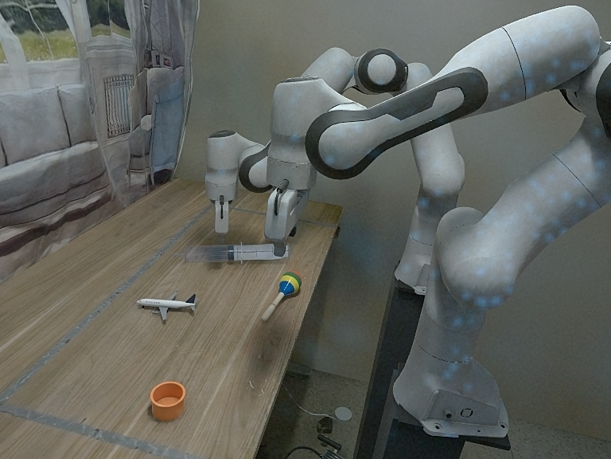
Q: Give me the range from the camera to the syringe at x=192, y=251. In metres, please. Return JSON.
A: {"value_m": 1.28}
Q: What's the distance from my viewpoint to the maraca at x=293, y=281? In metres, please. Return JSON.
A: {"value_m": 1.18}
Q: Out of the toy plane at x=156, y=303 and the spot at x=587, y=362, which is closer in? Return JSON.
A: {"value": "toy plane at x=156, y=303"}
Q: How far would I have to move to get from the toy plane at x=156, y=303 to the orange cup at x=162, y=402 in a straight line? In metres, please. Return JSON.
A: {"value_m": 0.30}
Q: For this photo, is the orange cup at x=162, y=402 or the spot at x=445, y=38 closer to the camera? Return JSON.
A: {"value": "orange cup at x=162, y=402"}
Q: What is the distance between the camera and the spot at x=538, y=407? In metres, please. Return JSON.
A: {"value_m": 2.01}
Q: Depth of the spot at x=409, y=112 from the viewer? In metres, please. Return JSON.
A: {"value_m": 0.61}
